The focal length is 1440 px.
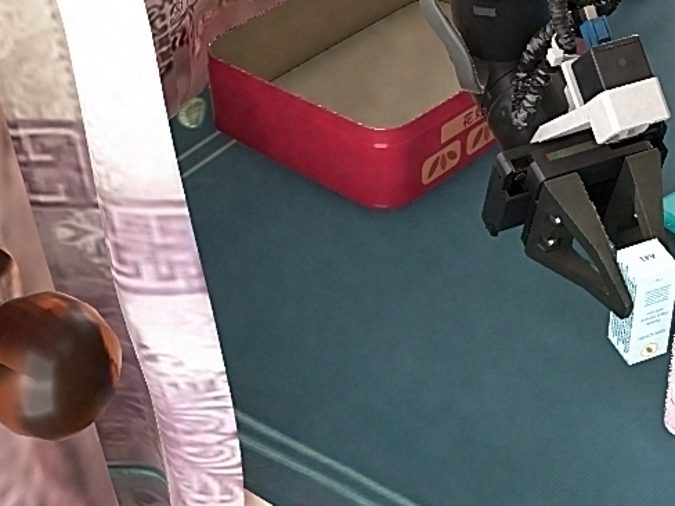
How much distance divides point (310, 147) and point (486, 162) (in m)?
0.124

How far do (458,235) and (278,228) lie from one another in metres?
0.118

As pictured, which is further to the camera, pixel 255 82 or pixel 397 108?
pixel 397 108

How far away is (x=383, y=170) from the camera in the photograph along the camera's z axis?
37.07 inches

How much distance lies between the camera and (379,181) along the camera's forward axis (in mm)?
947

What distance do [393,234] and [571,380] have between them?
17.5cm

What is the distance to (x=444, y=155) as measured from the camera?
38.25 inches

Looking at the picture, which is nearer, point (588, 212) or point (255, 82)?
point (588, 212)

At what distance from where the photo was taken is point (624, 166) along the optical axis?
0.784m

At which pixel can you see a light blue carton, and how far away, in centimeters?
[652,281], 74.9 centimeters

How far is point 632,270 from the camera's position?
0.750 metres

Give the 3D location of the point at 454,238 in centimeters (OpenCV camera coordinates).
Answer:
(7.6, -0.9, 93.1)

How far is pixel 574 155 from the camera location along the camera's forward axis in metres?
0.779

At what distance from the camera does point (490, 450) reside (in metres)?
0.777

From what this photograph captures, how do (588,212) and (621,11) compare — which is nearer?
(588,212)

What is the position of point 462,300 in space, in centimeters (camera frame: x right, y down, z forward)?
(7.7, 2.9, 88.1)

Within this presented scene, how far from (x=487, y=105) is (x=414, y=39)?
31.4cm

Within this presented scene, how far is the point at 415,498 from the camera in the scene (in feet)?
2.465
